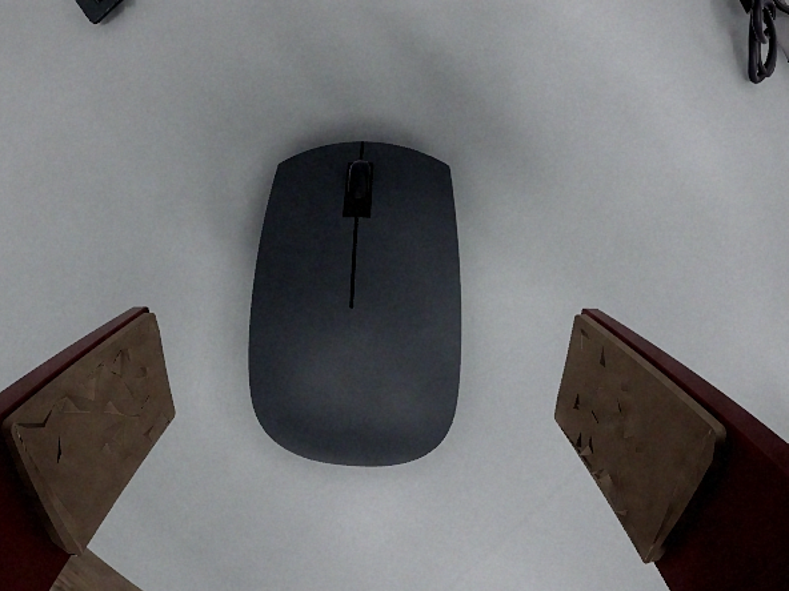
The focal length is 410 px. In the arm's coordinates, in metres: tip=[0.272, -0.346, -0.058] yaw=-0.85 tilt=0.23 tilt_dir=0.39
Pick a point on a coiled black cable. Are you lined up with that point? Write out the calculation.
Coiled black cable: pixel (753, 76)
Where the gripper would land: (355, 336)
Gap right in the image ≈ 0.227 m
Gap up in the image ≈ 0.142 m
Image right, in the arm's axes = (cos(yaw), sin(yaw)) = (cos(-0.85), sin(-0.85)) = (0.660, -0.751)
Image up, in the arm's axes = (-sin(yaw), cos(yaw)) = (0.751, 0.660)
Move = gap right × image right + gap up × image up = 0.227 × (0.660, -0.751) + 0.142 × (0.751, 0.660) = (0.256, -0.077) m
Target = tip + move = (0.272, -0.346) + (0.256, -0.077) = (0.528, -0.423) m
Length of the move = √(0.256² + (-0.077)²) = 0.267 m
Lined up (within 0.02 m)? 0.267 ≥ 0.02, so no
